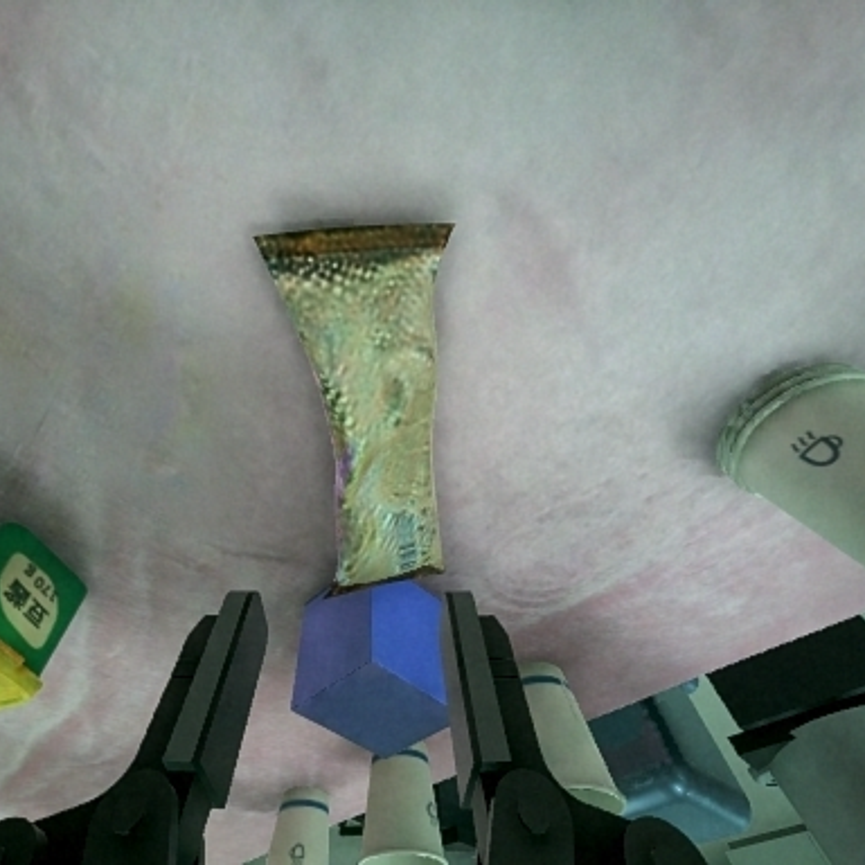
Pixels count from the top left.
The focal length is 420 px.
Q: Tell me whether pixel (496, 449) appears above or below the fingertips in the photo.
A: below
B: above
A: B
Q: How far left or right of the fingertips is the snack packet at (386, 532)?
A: Right by 1.0 cm
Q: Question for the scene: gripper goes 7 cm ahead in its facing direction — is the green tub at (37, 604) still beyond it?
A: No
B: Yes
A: B
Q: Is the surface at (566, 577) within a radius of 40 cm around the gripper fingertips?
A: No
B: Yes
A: B
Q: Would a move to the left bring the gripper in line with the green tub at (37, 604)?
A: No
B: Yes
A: B
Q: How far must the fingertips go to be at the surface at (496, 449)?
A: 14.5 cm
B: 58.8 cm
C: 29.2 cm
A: A
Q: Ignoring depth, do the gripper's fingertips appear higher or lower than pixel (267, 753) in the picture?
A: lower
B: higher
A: B
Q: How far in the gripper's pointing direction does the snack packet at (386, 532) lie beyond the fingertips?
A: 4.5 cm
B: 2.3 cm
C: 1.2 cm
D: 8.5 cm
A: D
